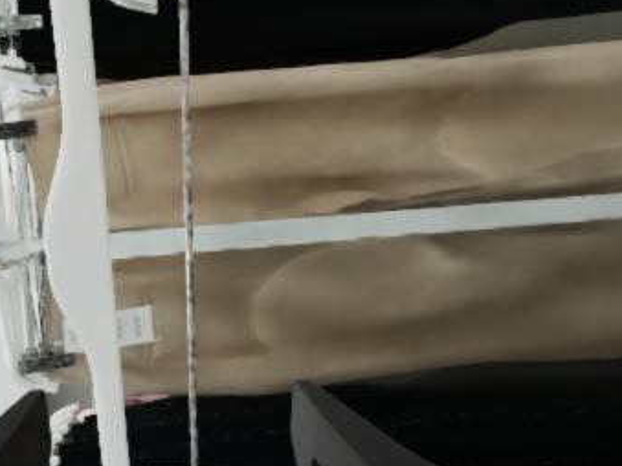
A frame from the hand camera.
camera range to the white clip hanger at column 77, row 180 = 18.8 cm
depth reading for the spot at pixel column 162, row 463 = 62.3 cm
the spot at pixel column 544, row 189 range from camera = 75.4 cm
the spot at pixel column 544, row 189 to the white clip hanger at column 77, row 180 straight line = 66.1 cm
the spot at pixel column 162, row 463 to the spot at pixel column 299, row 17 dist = 53.3 cm
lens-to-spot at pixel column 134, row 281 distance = 60.7 cm
